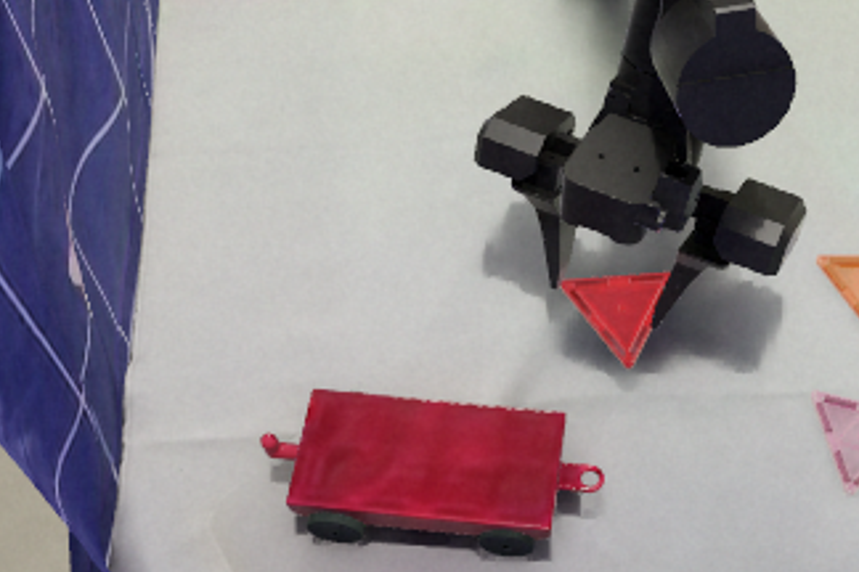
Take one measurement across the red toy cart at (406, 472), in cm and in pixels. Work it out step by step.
Physical size ≈ 17.5 cm
Endpoints: (294, 462), (597, 489)
Apparent size = √((597 − 294)² + (489 − 462)²) = 304 px
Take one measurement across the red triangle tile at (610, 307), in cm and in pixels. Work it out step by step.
Physical size ≈ 5.6 cm
Endpoints: (565, 292), (651, 321)
Apparent size = √((651 − 565)² + (321 − 292)²) = 91 px
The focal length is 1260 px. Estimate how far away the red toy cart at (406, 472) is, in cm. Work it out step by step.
Depth = focal length × physical size / apparent size = 1260 × 17.5 / 304 = 72.5 cm
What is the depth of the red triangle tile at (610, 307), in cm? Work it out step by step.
Depth = focal length × physical size / apparent size = 1260 × 5.6 / 91 = 77.5 cm
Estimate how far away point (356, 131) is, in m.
0.89
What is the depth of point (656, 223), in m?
0.64
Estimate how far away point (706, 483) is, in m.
0.76
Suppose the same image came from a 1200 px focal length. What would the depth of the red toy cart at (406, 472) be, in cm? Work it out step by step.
Depth = focal length × physical size / apparent size = 1200 × 17.5 / 304 = 69.1 cm
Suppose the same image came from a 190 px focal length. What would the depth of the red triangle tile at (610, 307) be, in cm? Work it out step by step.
Depth = focal length × physical size / apparent size = 190 × 5.6 / 91 = 11.7 cm
